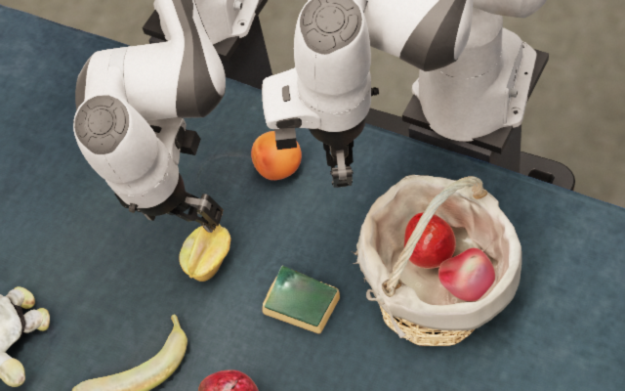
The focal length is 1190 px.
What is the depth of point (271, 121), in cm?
141.9
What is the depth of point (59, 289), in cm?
182.5
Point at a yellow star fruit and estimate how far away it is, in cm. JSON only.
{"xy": [201, 259], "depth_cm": 176.3}
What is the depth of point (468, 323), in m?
1.62
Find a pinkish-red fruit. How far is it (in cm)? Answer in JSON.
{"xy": [459, 278], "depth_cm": 165.5}
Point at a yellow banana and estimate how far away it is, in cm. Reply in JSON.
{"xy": [163, 367], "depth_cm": 169.7}
